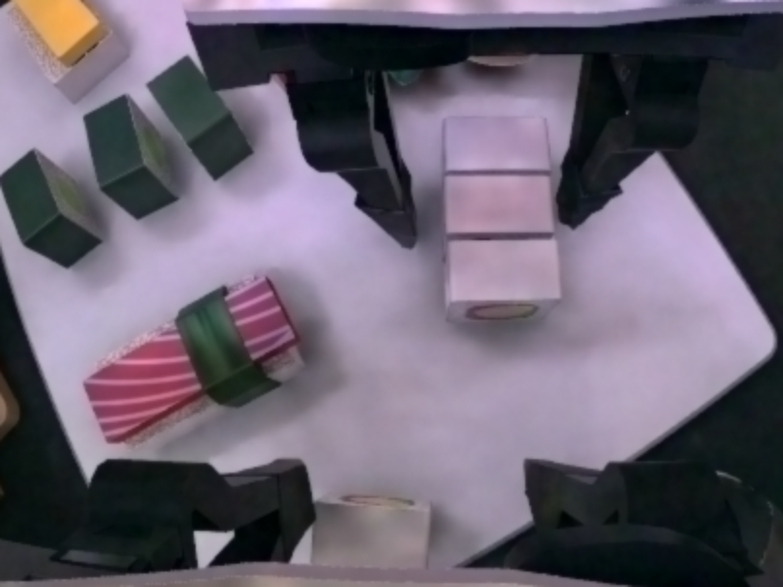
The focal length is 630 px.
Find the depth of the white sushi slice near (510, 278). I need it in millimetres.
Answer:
201mm
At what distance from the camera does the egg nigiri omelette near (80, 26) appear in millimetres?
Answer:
224mm
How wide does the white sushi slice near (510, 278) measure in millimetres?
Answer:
37mm
